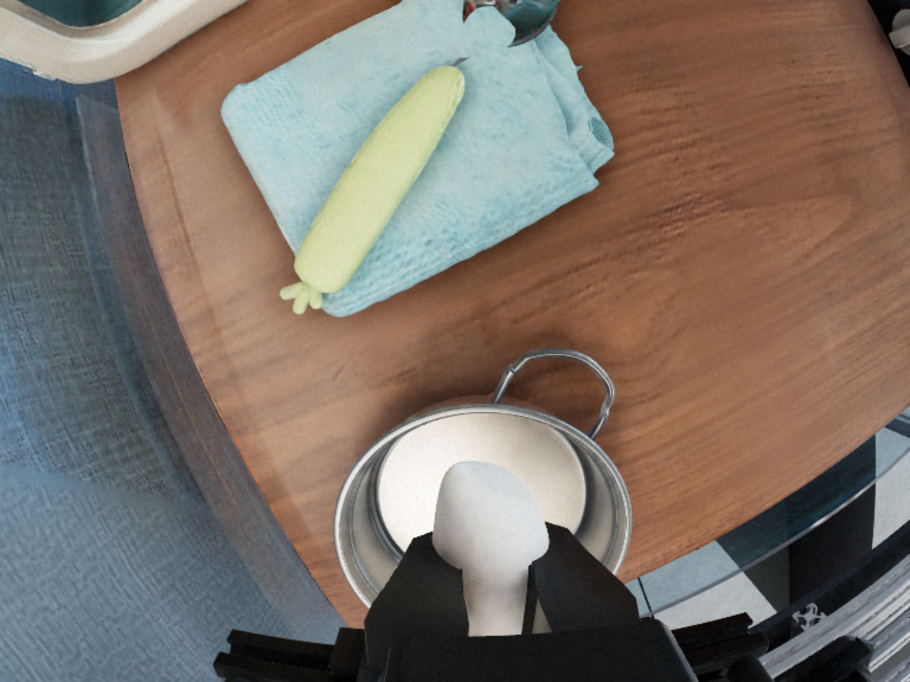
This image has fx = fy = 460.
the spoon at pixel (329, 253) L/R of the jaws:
Left.
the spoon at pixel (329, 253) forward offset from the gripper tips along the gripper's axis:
4.4 cm.
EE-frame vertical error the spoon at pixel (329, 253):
7.5 cm up.
